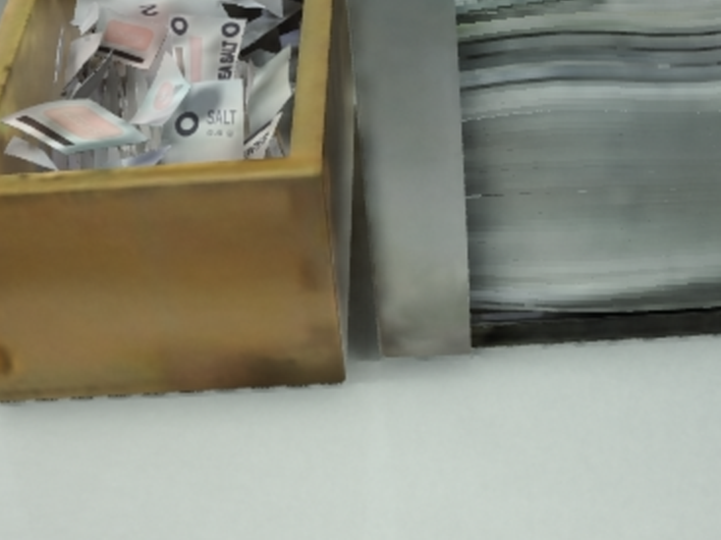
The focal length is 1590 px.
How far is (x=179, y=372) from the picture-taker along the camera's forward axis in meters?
0.390

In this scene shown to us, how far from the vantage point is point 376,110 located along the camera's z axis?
354 mm

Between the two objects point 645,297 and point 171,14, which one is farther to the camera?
point 171,14

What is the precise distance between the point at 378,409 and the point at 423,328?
0.077 ft

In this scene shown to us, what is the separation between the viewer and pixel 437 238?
37.4 centimetres

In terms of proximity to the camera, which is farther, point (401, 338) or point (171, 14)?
point (171, 14)

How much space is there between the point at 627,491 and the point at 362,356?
80 mm

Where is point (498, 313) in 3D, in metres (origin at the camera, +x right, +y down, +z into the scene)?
(0.035, 0.011, 0.401)

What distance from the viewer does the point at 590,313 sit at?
0.398 metres

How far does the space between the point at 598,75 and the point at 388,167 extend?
0.168 feet

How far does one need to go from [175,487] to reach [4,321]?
0.059 metres

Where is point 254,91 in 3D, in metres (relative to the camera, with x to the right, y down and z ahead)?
(-0.027, -0.046, 0.411)

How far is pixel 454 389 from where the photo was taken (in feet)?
1.270

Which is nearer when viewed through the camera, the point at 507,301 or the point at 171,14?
the point at 507,301

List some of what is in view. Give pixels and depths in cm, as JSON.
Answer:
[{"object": "silver napkin holder", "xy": [409, 297], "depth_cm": 38.6}, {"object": "packet", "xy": [67, 130], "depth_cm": 37.7}]

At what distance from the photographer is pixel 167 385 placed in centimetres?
39.3

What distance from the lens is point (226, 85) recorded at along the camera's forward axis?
0.400 metres

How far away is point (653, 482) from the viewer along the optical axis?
1.168 ft
